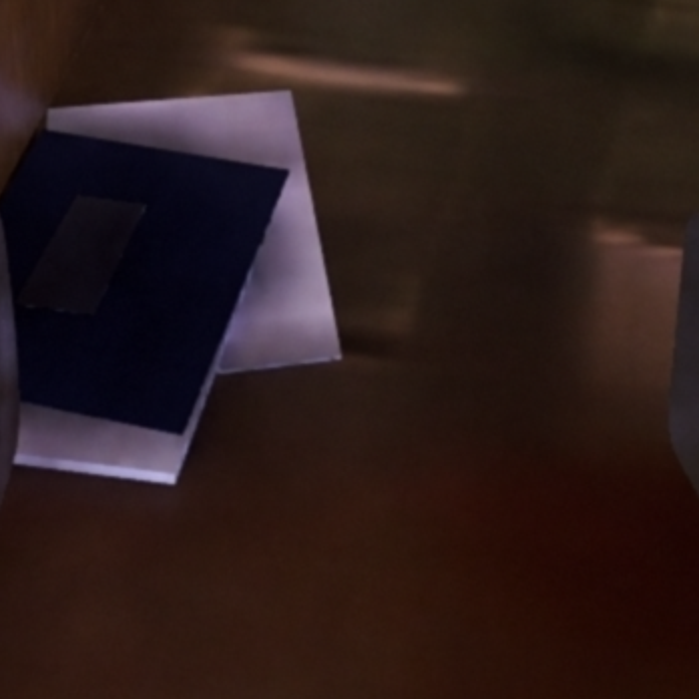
(1) Figure out whether the surface at (163, 137) or the cards at (121, 322) is nearer the camera.
Solution: the cards at (121, 322)
(2) Please tell me the depth of the surface at (462, 169) as seen from the camera. Roughly is fine.
Solution: about 12in
(3) Can you tell how far the surface at (501, 231) is from the camera? Roughly is fine.
Solution: about 11in
